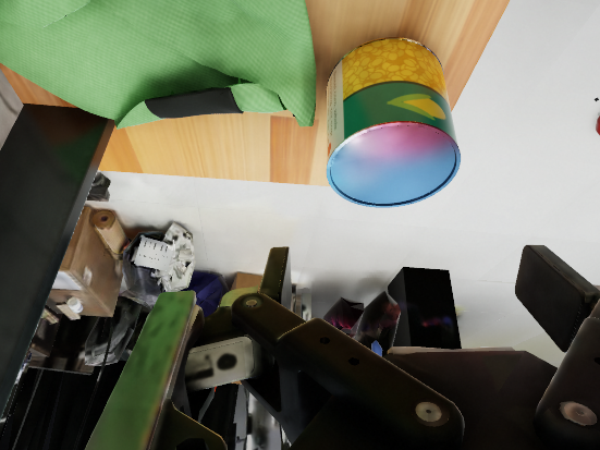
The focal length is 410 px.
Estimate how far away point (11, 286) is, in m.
0.189
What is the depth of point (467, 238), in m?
1.525
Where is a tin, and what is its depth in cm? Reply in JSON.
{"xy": [380, 107], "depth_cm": 17.8}
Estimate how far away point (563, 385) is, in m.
0.076
